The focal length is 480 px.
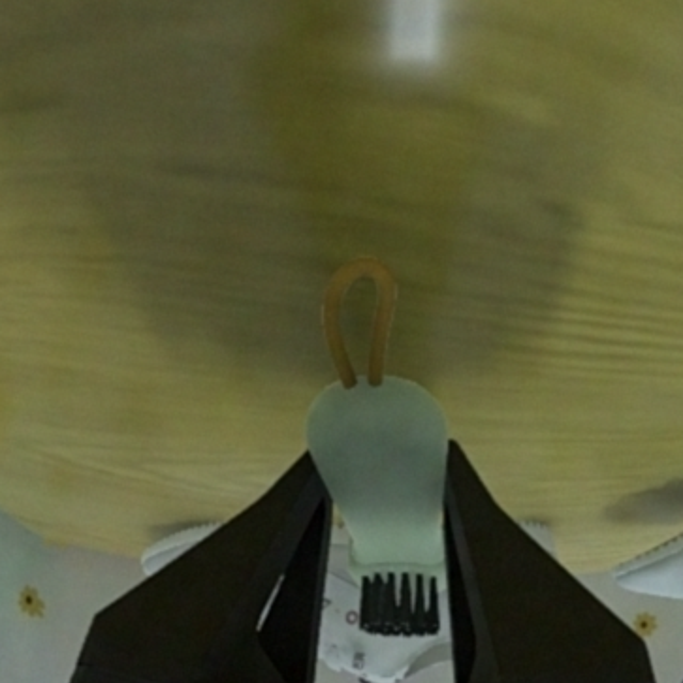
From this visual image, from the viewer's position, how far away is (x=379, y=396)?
0.270ft

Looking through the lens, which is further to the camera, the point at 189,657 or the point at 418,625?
the point at 418,625

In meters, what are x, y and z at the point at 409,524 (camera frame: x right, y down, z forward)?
(0.017, 0.047, 0.118)

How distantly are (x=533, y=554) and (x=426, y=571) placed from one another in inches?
3.95

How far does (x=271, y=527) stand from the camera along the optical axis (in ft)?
0.255

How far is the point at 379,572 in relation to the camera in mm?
158

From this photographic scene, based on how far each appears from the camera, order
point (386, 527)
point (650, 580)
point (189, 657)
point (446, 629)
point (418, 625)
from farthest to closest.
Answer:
point (446, 629)
point (650, 580)
point (418, 625)
point (386, 527)
point (189, 657)

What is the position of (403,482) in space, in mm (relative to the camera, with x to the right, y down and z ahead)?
(12, 29, 96)

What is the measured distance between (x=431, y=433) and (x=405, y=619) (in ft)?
0.322

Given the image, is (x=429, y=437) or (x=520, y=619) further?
(x=429, y=437)

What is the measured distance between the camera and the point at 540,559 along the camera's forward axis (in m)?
0.062

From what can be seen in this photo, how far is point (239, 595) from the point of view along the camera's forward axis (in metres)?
0.060

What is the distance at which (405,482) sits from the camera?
0.096m

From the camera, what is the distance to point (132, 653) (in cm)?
4.8

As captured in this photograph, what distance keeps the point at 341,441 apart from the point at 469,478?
0.094 ft

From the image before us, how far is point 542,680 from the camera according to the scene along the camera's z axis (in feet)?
0.133
